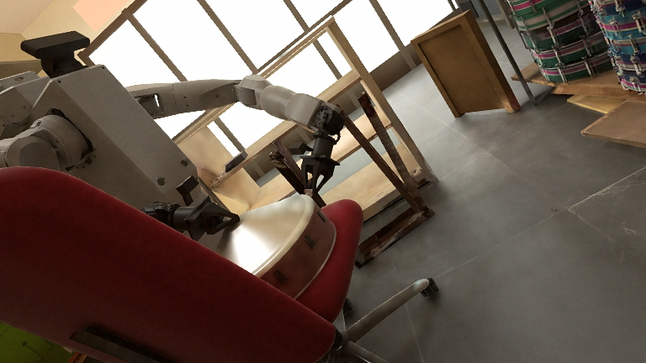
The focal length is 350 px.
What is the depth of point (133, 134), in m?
1.048
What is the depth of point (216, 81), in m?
1.279
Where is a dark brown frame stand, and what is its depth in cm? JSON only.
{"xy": [383, 243], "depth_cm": 142.4}
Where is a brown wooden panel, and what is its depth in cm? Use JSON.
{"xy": [459, 38], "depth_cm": 164.7}
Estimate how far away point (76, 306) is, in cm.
47.8
